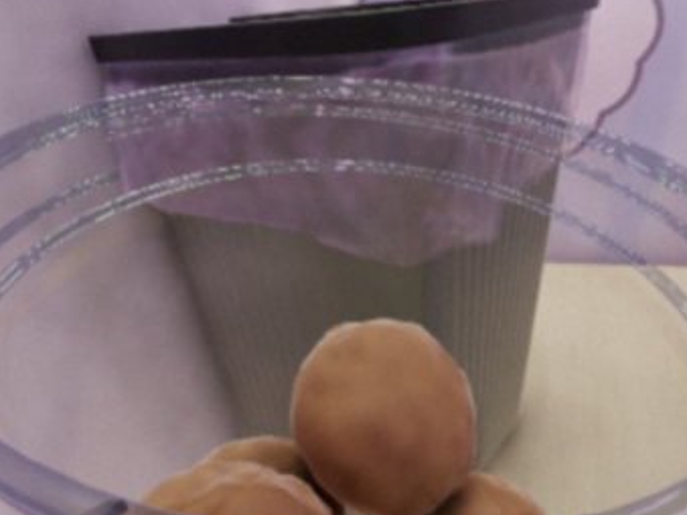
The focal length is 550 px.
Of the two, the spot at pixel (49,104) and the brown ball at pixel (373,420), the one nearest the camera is the brown ball at pixel (373,420).
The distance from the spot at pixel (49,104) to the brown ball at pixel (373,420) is 224 millimetres.
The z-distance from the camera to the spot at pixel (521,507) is 90 millimetres.
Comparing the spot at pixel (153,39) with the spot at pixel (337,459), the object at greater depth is the spot at pixel (153,39).
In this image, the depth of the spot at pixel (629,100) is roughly 580 millimetres.
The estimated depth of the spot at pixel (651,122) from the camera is 579 millimetres.
